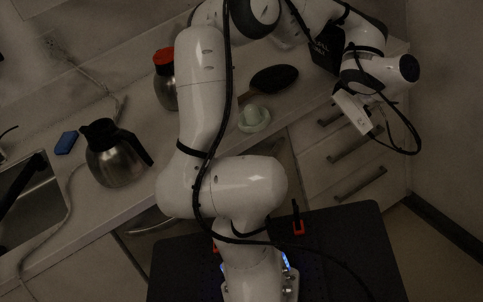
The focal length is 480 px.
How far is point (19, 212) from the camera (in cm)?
169.0
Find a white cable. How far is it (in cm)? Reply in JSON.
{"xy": [28, 253], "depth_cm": 131.0}
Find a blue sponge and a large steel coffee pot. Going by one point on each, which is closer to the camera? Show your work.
Blue sponge: at (65, 145), depth ≈ 161.5 cm
Large steel coffee pot: at (114, 149), depth ≈ 135.6 cm
Compare the depths: 135.6 < 161.5
Closer to the camera: large steel coffee pot
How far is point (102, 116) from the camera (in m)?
1.731
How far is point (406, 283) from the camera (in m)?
1.899
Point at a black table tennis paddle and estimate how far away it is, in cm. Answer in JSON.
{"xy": [270, 78], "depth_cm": 160.2}
